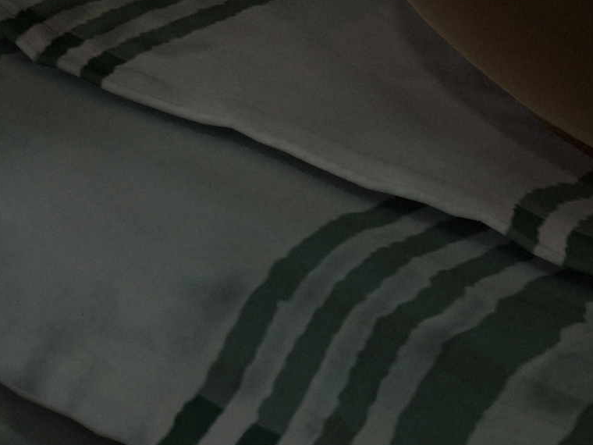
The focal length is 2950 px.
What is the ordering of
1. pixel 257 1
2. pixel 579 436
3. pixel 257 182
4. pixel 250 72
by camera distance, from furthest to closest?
pixel 257 1
pixel 250 72
pixel 257 182
pixel 579 436

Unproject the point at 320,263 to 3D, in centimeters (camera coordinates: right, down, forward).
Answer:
(0.4, 0.7, 53.1)

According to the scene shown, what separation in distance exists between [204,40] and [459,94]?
0.190 ft

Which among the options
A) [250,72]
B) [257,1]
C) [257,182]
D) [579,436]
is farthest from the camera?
[257,1]

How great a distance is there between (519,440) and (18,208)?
0.102 m

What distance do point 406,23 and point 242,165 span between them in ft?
0.388

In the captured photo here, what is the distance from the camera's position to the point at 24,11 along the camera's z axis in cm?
58.9

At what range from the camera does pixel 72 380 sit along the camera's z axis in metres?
0.517

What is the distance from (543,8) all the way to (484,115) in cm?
7.0

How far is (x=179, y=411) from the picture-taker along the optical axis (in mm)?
511

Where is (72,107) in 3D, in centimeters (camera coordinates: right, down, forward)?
(-4.3, -2.2, 56.4)

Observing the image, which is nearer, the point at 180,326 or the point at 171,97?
the point at 180,326

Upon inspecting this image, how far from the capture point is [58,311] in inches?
20.69

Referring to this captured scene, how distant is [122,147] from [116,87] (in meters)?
0.021

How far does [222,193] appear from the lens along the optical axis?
543 mm

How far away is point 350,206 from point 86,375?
0.065 meters

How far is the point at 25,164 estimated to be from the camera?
0.545 meters

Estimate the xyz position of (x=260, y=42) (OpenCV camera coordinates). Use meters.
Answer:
(-0.007, -0.037, 0.613)

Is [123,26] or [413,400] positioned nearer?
[413,400]

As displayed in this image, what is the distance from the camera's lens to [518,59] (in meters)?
0.571

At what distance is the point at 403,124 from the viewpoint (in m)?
0.581

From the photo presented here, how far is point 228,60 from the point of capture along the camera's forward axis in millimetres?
593
